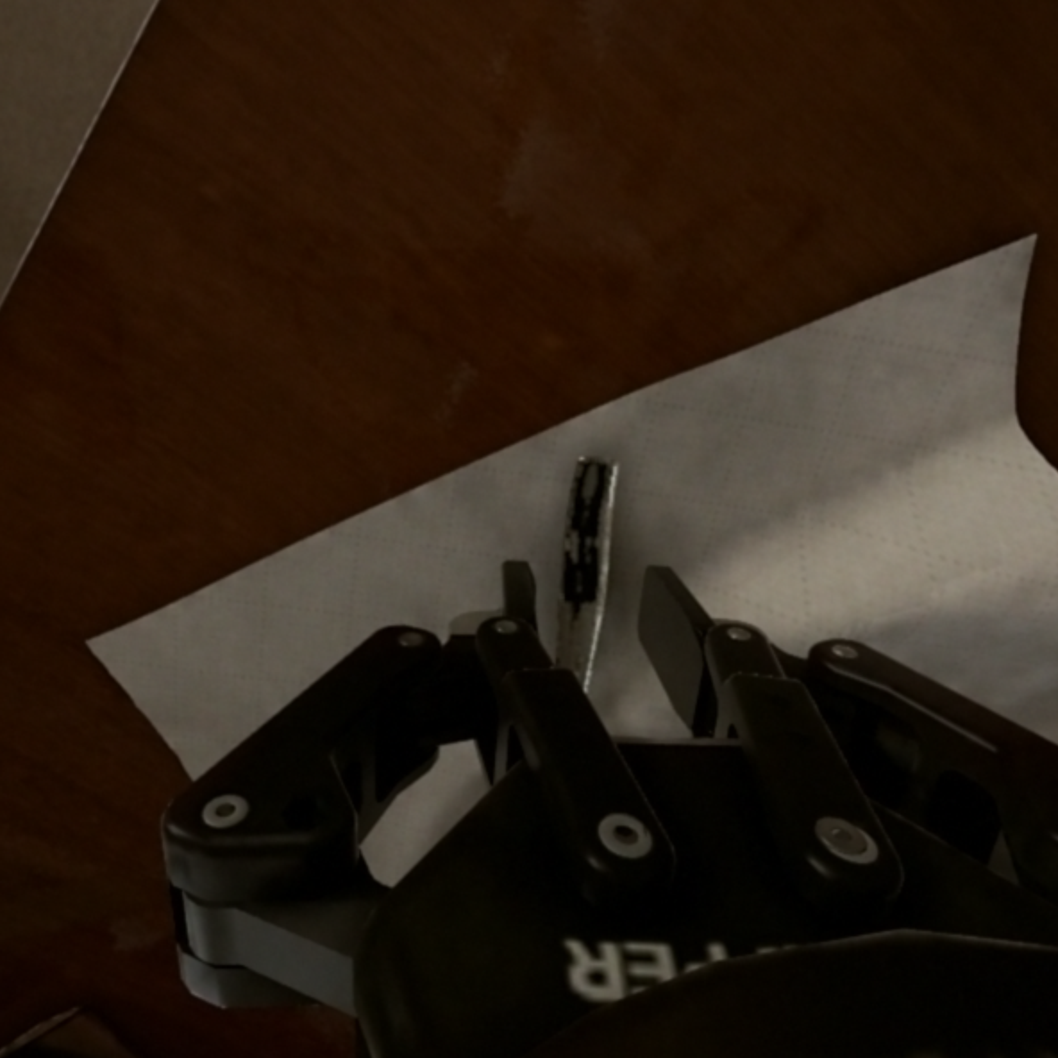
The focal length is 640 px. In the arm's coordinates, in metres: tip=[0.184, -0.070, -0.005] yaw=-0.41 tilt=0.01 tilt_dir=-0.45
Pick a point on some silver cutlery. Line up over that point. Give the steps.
Silver cutlery: pixel (590, 583)
Going straight down, the gripper lands at: (574, 574)
Offset right in the image ≈ 0.004 m
Offset up in the image ≈ -0.002 m
Image right, in the arm's axes = (cos(yaw), sin(yaw)) = (cos(-0.41), sin(-0.41)) = (0.917, -0.399)
Image up, in the arm's axes = (-sin(yaw), cos(yaw)) = (0.399, 0.917)
Move = offset right × image right + offset up × image up = 0.004 × (0.917, -0.399) + (-0.002) × (0.399, 0.917) = (0.003, -0.003) m
New position = tip + move = (0.184, -0.070) + (0.003, -0.003) = (0.187, -0.073) m
Length of the move = √(0.003² + (-0.003)²) = 0.004 m
Lined up already (within 0.02 m)? 0.004 < 0.02, so yes
